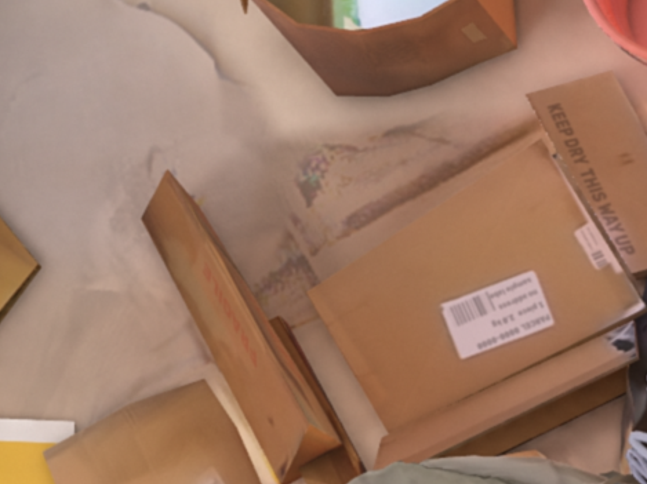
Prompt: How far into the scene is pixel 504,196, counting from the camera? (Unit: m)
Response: 4.2 meters.

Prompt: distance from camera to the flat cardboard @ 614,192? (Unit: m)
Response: 4.1 meters.

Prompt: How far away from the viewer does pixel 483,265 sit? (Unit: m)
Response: 4.1 meters.

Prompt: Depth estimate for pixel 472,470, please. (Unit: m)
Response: 3.7 meters.

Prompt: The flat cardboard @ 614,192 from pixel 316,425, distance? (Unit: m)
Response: 0.5 meters.

